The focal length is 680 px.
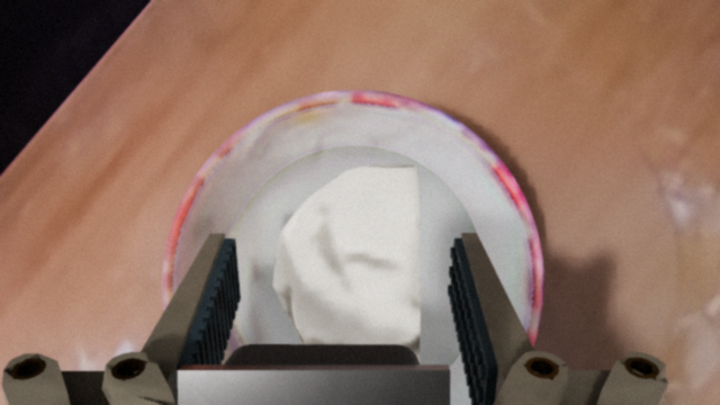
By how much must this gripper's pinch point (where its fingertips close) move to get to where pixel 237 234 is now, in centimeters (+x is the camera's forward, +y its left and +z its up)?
(4.8, 3.9, 0.4)

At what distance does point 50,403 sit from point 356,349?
0.219 ft

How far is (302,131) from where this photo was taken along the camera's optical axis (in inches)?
8.92

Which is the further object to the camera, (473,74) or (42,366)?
(473,74)

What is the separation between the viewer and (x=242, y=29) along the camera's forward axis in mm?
276

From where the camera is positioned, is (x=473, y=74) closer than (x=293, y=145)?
No

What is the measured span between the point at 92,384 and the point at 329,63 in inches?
6.92

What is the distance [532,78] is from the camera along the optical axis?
27.5cm

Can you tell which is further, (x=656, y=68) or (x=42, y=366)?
(x=656, y=68)

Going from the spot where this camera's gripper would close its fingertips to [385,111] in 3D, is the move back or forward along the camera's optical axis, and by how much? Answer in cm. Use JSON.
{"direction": "forward", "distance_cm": 2.6}

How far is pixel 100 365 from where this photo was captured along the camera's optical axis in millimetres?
266

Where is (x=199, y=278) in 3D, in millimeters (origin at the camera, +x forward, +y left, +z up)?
(163, 38, -18)

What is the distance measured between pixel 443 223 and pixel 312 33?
97 millimetres

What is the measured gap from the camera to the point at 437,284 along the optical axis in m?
0.238

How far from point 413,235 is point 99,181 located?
13.9cm

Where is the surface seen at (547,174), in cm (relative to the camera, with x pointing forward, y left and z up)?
(27.2, -7.5, 1.1)

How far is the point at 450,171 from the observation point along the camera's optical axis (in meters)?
0.234

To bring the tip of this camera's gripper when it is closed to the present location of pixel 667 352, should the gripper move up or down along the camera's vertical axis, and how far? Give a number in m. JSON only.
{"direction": "down", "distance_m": 0.043}

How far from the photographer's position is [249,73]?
274 millimetres

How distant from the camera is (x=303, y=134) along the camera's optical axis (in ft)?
0.750

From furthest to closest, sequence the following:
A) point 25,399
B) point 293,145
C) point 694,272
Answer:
point 694,272 > point 293,145 > point 25,399

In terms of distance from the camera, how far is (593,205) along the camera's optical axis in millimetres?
271

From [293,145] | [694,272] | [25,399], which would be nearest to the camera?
[25,399]

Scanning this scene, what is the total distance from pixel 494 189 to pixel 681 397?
0.124 meters

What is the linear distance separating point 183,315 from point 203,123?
13.8 cm

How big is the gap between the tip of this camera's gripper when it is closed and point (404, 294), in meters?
0.022

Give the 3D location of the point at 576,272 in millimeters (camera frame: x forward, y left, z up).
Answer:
(269, -86, -28)
